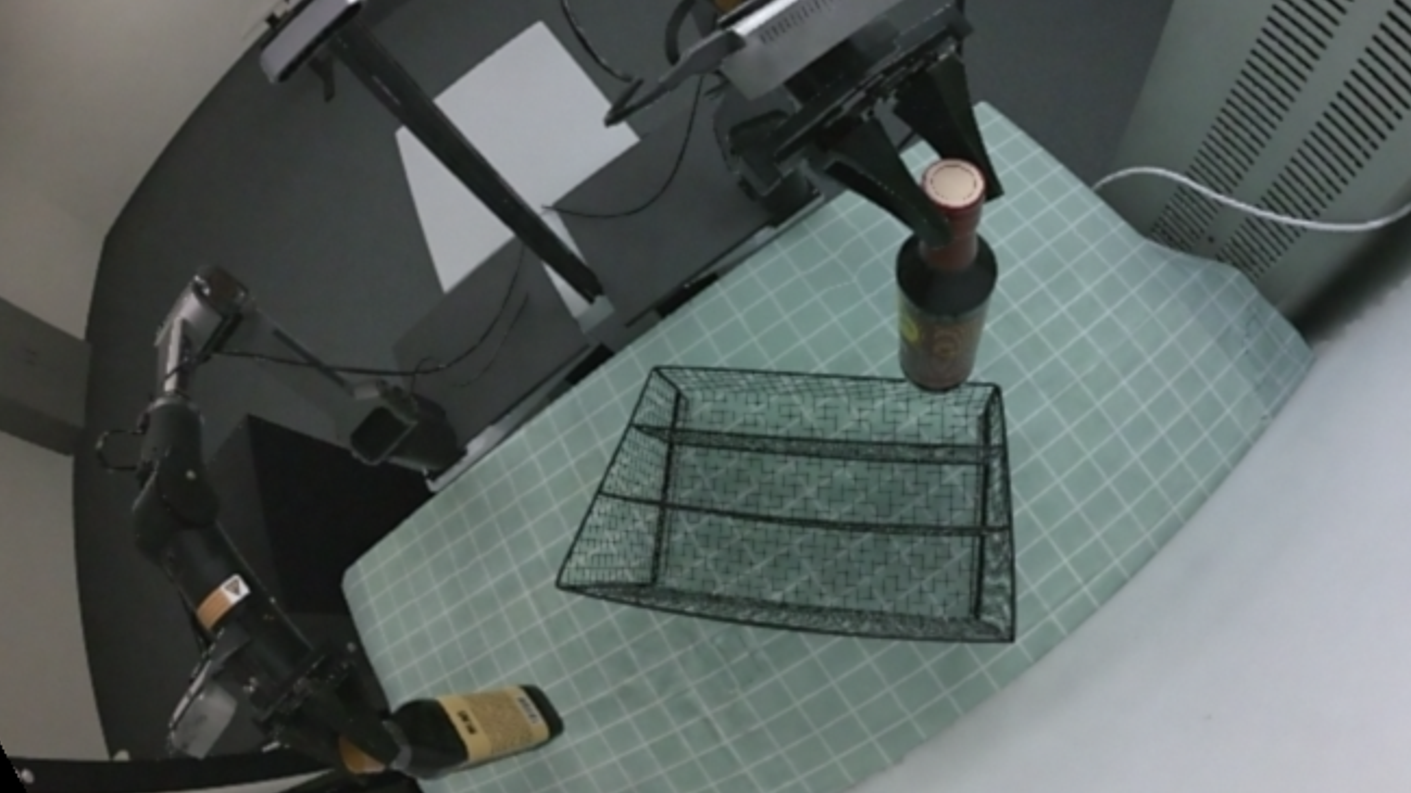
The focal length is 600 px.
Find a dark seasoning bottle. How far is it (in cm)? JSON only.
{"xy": [927, 318], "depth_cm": 34.9}
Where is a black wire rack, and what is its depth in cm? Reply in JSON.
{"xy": [959, 455], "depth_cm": 54.4}
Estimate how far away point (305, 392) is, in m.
0.542
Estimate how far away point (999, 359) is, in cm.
67.4
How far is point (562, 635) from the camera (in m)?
0.652
